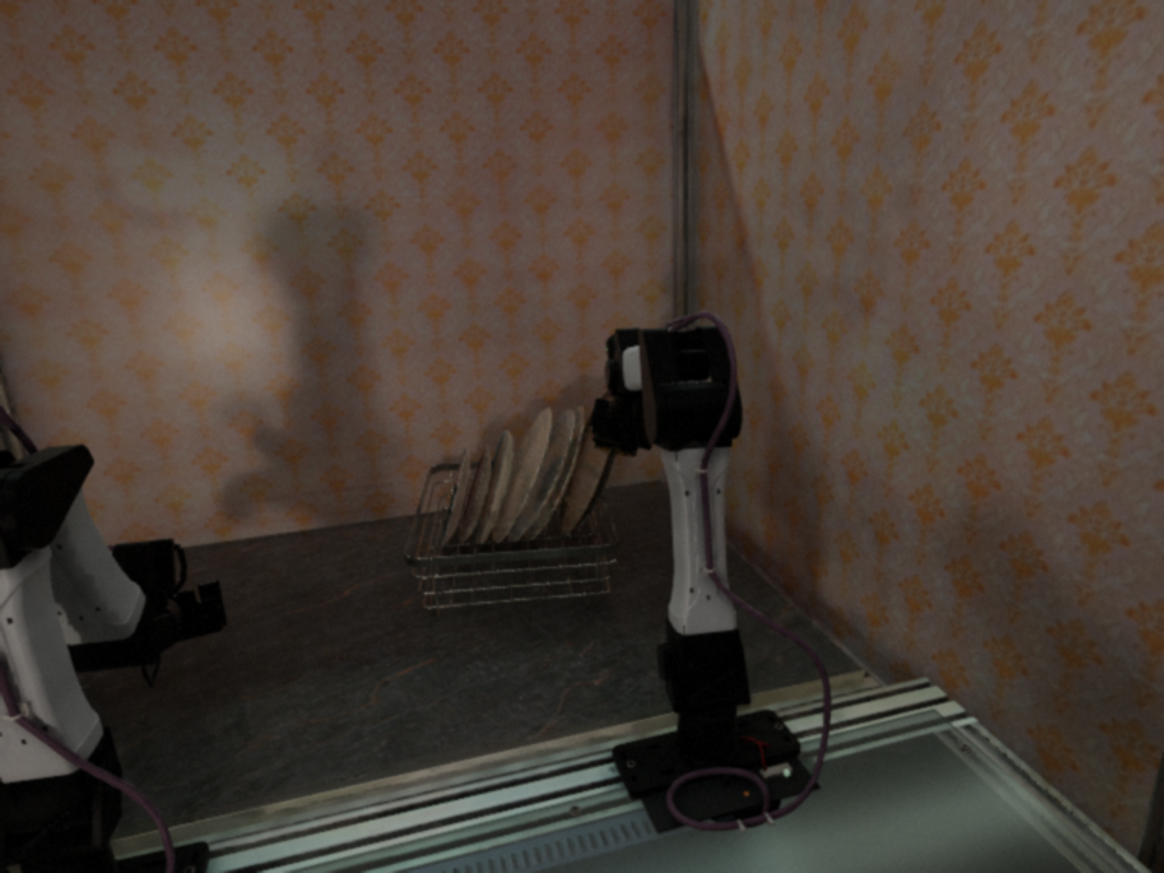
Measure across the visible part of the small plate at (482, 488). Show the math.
Real size ≈ 15.4 cm
Opposite edges: (464, 542), (489, 454)
Size in pixels = √((489 − 464)² + (542 − 454)²) = 91 px
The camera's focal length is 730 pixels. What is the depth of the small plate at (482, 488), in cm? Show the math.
Distance = focal length × real size ÷ size in pixels = 730 × 15.4 ÷ 91 = 123.5 cm
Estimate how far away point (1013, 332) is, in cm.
74.1
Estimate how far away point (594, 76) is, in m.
1.32
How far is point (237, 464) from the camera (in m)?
1.35
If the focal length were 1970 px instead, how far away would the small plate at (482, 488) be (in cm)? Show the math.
Distance = focal length × real size ÷ size in pixels = 1970 × 15.4 ÷ 91 = 333.4 cm
